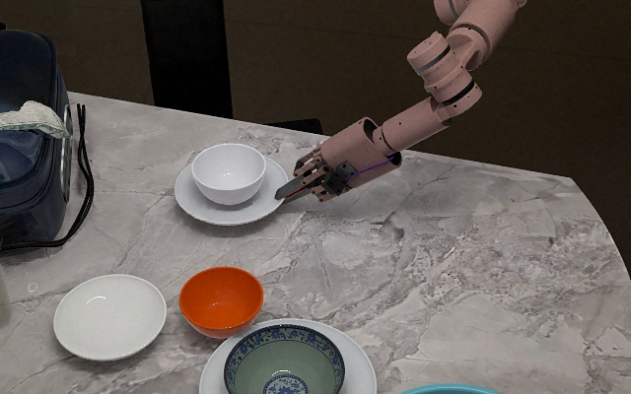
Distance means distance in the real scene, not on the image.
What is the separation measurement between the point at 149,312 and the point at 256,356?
7.17 inches

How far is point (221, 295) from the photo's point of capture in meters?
1.552

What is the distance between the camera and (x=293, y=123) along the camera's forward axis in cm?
251.5

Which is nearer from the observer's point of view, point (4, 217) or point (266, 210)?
point (4, 217)

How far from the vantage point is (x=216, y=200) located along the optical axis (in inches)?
65.24

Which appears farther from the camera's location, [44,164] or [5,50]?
[5,50]

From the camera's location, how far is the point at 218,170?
1723 millimetres

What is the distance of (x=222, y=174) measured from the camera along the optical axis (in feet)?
5.656

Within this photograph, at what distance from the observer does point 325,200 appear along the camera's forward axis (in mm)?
1646

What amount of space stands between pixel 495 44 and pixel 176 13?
1.958ft

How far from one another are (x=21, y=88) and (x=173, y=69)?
0.362m

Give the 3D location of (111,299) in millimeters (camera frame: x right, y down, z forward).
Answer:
(-286, 145, 1554)

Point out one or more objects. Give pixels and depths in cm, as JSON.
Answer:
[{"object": "orange bowl", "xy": [216, 296], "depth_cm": 155.1}, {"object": "white bowl", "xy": [233, 163], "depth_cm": 172.5}, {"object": "white dish", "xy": [107, 332], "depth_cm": 151.5}]

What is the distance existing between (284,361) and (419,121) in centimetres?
37.1

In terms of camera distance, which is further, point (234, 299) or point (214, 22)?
point (214, 22)

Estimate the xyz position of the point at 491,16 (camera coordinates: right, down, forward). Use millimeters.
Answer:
(245, -252, 1536)

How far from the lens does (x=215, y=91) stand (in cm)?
199.2

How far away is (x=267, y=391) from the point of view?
1.429 metres
